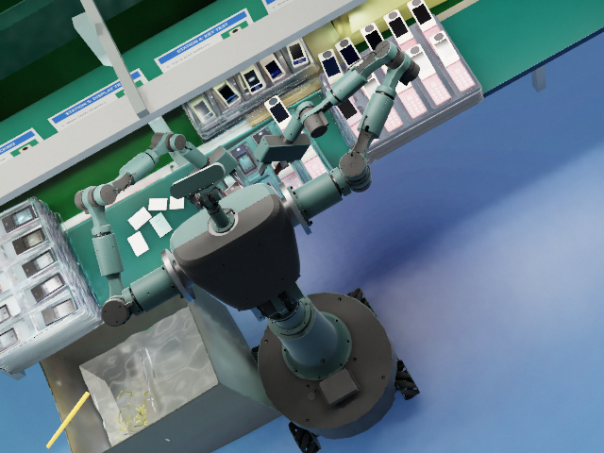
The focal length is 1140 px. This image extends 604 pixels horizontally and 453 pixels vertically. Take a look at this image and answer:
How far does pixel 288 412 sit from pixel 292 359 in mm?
186

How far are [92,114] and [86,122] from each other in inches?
1.03

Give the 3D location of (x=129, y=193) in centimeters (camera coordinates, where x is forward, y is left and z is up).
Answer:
(379.7, 57.1, 10.8)

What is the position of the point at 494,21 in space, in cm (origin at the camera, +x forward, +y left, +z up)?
(372.2, -62.4, 66.7)

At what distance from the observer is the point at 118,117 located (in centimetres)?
295.3

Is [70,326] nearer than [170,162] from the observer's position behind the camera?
Yes

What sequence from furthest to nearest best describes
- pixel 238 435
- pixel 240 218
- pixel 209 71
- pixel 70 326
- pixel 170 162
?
pixel 238 435, pixel 170 162, pixel 70 326, pixel 240 218, pixel 209 71

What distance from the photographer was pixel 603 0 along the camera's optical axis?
366.2 cm

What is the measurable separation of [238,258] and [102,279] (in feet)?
2.448

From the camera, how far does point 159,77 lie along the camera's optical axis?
9.736ft

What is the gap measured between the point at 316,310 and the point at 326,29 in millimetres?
943

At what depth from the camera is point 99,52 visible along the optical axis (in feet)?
10.148

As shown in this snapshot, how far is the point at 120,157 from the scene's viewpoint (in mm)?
3872

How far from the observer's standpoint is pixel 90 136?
2.953m

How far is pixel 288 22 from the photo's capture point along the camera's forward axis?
2.940 metres

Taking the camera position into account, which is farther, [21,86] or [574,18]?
[21,86]

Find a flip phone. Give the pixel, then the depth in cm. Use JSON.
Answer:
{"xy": [442, 48], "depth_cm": 361.2}

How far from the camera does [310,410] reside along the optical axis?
3958mm
